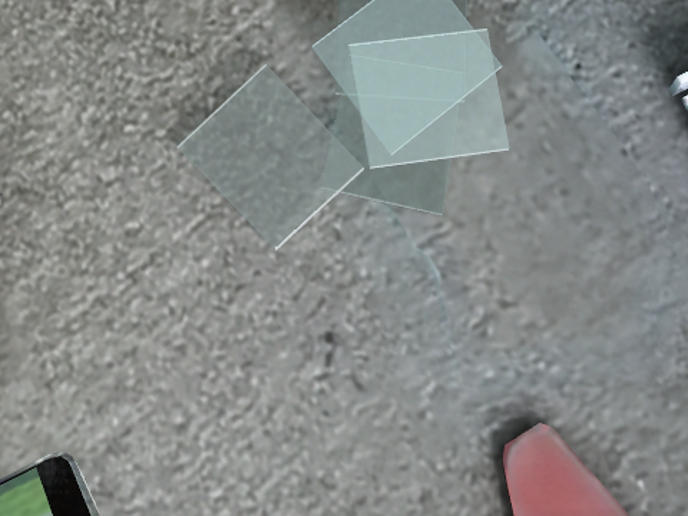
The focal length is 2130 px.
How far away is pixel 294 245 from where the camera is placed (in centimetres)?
99.6

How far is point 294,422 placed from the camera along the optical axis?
98.1 cm

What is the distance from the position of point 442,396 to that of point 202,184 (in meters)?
0.150

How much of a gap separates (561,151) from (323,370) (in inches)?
6.04

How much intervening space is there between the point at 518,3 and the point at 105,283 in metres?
0.237

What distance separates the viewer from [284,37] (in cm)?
101.4

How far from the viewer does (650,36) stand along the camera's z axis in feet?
3.343

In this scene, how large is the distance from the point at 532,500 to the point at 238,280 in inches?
6.67

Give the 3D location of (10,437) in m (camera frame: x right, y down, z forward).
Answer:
(-0.153, 0.082, 0.976)

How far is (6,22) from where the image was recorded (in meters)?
1.012

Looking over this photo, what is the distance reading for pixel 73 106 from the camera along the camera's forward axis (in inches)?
39.59

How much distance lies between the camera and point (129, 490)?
3.193 feet

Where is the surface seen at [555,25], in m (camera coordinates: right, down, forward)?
(0.101, -0.111, 1.019)

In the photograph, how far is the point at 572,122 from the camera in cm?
101.0

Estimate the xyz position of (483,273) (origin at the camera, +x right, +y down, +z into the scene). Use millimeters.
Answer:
(65, 7, 996)

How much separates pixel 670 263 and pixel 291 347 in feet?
0.595

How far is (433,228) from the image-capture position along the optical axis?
99.9cm

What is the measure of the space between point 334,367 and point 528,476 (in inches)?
4.01
